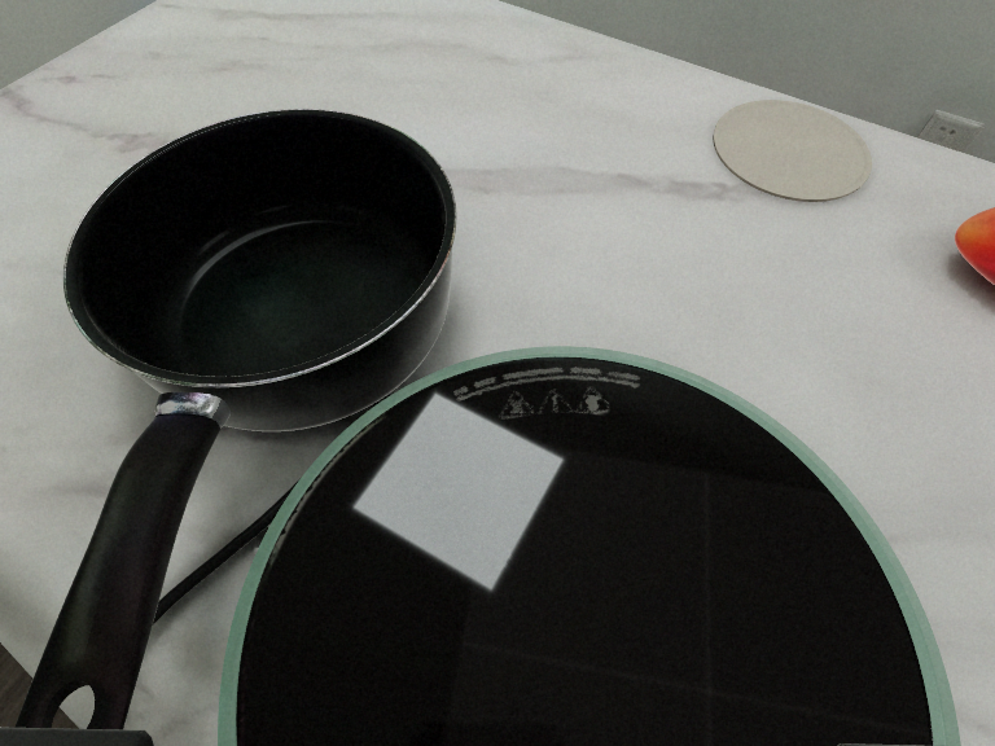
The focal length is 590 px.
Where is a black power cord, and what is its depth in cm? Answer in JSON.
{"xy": [165, 601], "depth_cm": 27.7}
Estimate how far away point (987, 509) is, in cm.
31.8
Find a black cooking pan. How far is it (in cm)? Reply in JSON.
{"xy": [276, 253], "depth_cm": 40.3}
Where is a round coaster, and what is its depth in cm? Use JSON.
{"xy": [759, 152], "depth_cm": 46.8}
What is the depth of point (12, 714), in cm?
88.2
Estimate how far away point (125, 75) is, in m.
0.52
